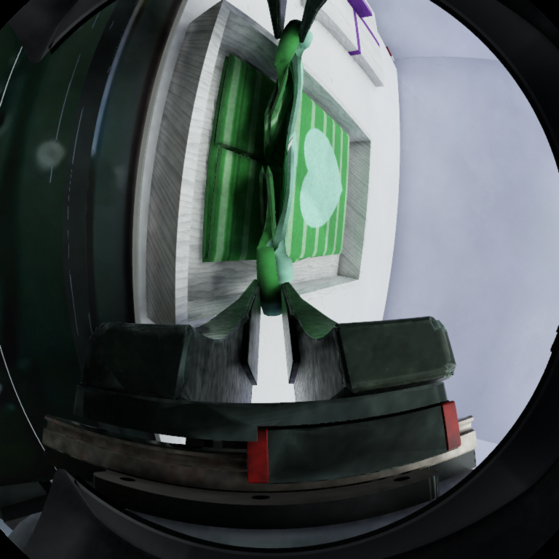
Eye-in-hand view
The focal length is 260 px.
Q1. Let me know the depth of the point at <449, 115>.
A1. 54.8cm

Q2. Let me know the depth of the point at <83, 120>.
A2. 9.2cm

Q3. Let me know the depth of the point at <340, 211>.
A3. 31.1cm

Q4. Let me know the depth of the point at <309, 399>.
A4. 7.1cm

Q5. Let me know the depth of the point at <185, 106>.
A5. 11.5cm

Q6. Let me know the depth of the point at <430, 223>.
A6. 64.9cm

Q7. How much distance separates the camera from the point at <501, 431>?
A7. 51.5cm

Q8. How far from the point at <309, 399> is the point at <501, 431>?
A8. 96.4cm

